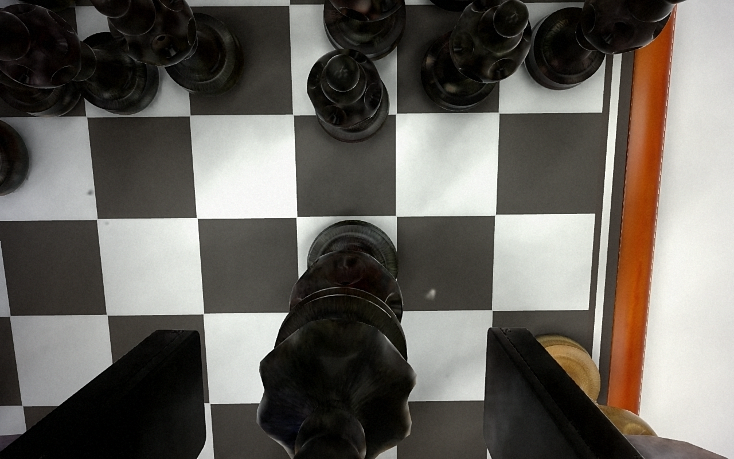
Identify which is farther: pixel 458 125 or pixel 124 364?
pixel 458 125

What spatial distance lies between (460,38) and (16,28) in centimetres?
11.2

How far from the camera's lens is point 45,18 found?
115 millimetres

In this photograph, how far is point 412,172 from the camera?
0.169 m

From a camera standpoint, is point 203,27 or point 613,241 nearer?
point 203,27

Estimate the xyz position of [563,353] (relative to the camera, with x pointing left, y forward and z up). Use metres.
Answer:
(-0.077, 0.170, -0.048)

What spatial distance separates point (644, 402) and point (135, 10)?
0.249 metres

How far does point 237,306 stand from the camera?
0.177m

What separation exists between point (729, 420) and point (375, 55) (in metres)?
0.232

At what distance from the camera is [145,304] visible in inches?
6.94

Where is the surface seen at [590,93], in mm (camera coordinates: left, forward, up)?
(-84, 165, 51)

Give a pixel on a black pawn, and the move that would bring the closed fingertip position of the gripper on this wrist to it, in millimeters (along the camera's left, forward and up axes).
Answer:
(209, 61), offset (49, 69, 85)

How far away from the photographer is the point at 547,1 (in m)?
0.160

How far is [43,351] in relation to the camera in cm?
17.9

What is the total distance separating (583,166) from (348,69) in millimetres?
114

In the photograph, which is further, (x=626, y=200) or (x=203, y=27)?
(x=626, y=200)

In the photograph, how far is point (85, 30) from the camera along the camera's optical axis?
160 mm

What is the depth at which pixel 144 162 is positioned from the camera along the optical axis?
168 millimetres
